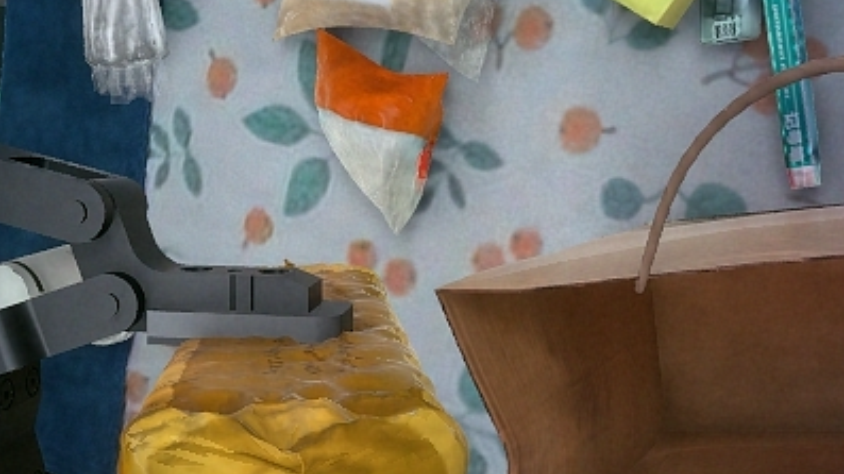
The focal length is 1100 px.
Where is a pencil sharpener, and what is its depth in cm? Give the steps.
Location: (728, 18)
Edges: (699, 5), (760, 5)
Size in the image = 760 - 699 = 61 px
True size ≈ 2.7 cm
Depth = focal length · true size / size in the image = 1100 · 2.7 / 61 = 48.7 cm
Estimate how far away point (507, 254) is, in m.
0.61
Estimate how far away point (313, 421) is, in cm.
14.8
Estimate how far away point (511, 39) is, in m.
0.60
